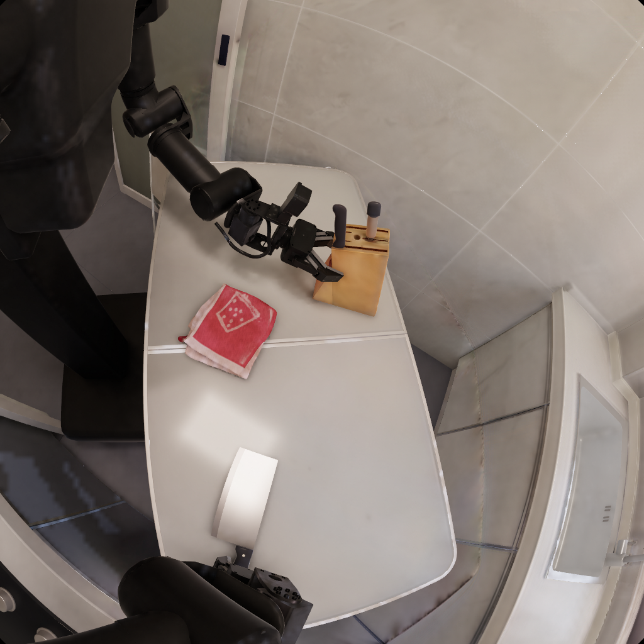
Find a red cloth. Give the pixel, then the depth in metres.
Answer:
(233, 334), 0.616 metres

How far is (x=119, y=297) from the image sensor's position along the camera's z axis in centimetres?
104.6

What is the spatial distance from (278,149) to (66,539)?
1.333 meters

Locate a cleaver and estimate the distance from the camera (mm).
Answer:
[241,482], 502 mm

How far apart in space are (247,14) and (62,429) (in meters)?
1.524

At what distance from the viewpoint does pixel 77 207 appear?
294 mm

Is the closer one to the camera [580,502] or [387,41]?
[387,41]

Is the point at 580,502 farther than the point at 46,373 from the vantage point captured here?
No

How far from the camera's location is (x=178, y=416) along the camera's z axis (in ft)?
1.729

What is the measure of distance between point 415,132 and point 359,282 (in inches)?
21.53

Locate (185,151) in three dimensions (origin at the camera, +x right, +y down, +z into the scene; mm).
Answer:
(-273, -339, 515)

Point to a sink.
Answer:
(580, 532)

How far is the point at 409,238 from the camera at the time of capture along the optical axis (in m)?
1.107

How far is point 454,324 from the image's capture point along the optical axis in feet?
4.400

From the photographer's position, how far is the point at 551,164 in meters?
0.634

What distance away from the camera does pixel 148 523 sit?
79.4 centimetres

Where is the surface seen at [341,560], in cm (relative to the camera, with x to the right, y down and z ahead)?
(3.7, 46.0, 47.8)

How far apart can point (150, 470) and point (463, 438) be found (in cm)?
107.1

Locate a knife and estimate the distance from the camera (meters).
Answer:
(341,243), 0.542 meters

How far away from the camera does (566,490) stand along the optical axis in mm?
540

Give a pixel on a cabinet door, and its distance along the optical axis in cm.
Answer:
(494,389), 106.7 cm

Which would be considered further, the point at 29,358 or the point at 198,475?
the point at 29,358
